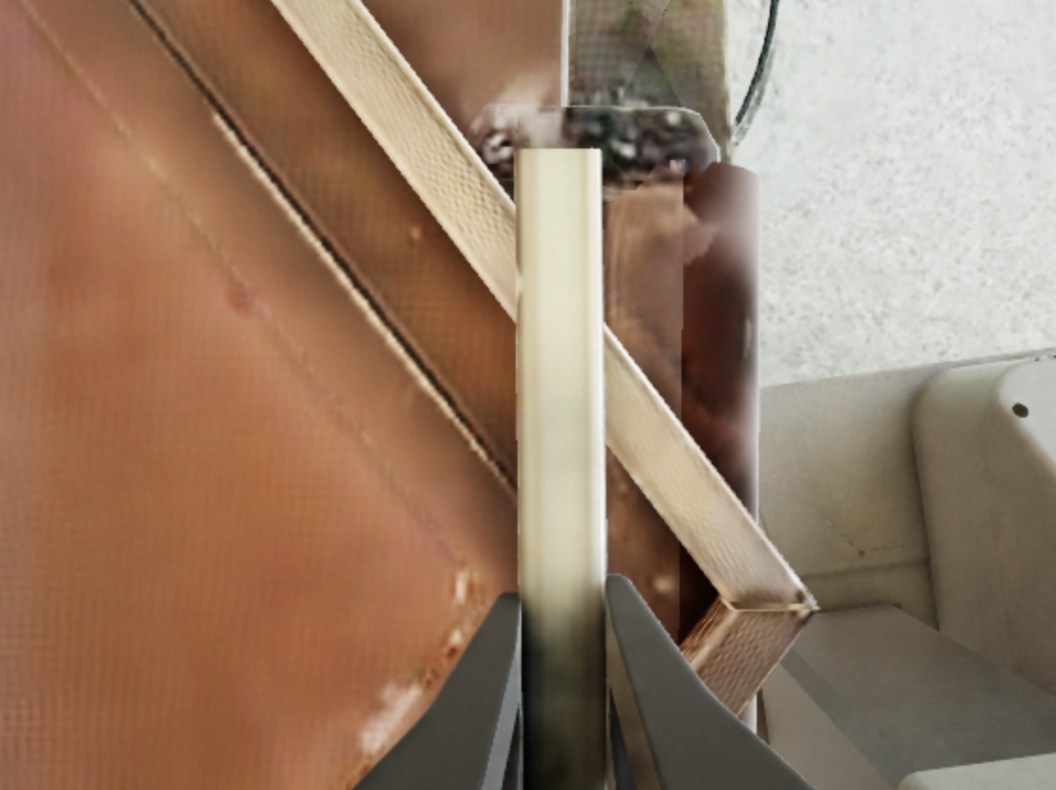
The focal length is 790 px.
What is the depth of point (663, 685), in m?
0.077
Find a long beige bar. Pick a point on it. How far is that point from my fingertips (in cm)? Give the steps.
Where the fingertips would meet: at (563, 615), depth ~ 11.3 cm
Long beige bar: at (567, 723), depth ~ 10.5 cm
Ahead = object depth - fingertip depth = 10.5 - 11.3 = -0.8 cm
Right of the fingertips ~ 0.0 cm
Down from the fingertips ~ 1.2 cm
Distance = sqrt(ahead**2 + right**2 + down**2) = sqrt((-0.8)**2 + 0.0**2 + 1.2**2) = 1.4 cm
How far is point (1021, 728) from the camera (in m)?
0.396
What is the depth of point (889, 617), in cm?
60.4
